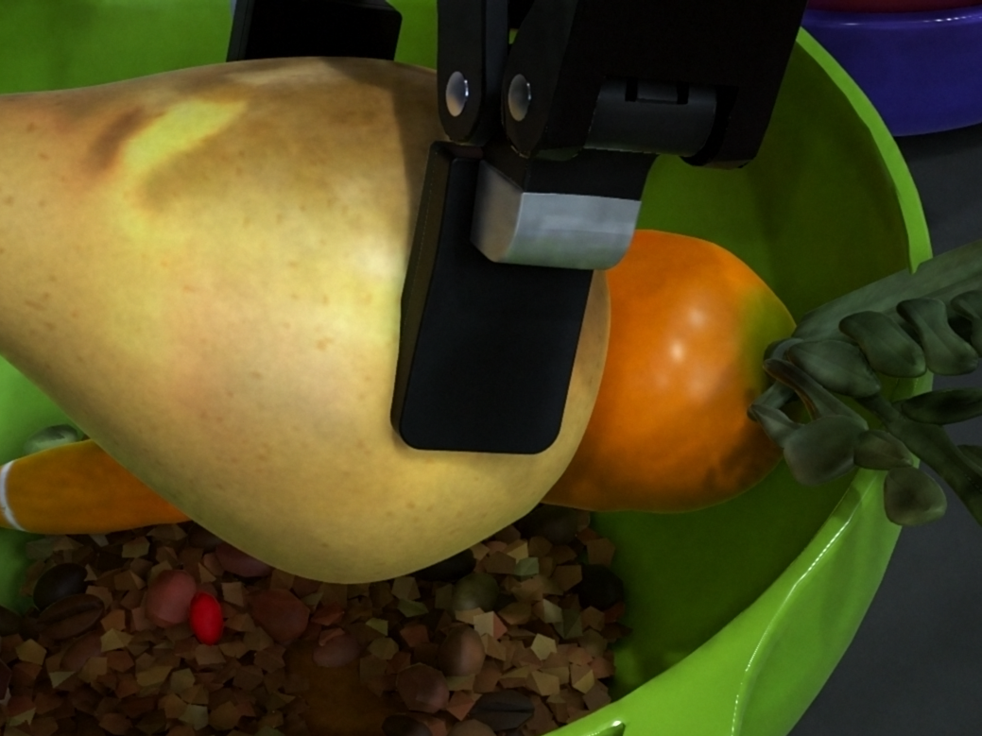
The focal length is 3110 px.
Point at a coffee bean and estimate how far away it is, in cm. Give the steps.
Pixel: (73, 619)
Edges: (43, 627), (104, 604)
Span in pixels = sqrt((104 - 43)**2 + (627 - 604)**2) = 65 px
Physical span ~ 1.1 cm
Depth = focal length * physical span / span in pixels = 3110 * 1.1 / 65 = 52.6 cm
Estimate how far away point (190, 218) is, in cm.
37.0
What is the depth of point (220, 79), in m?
0.385
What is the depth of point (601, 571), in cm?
49.7
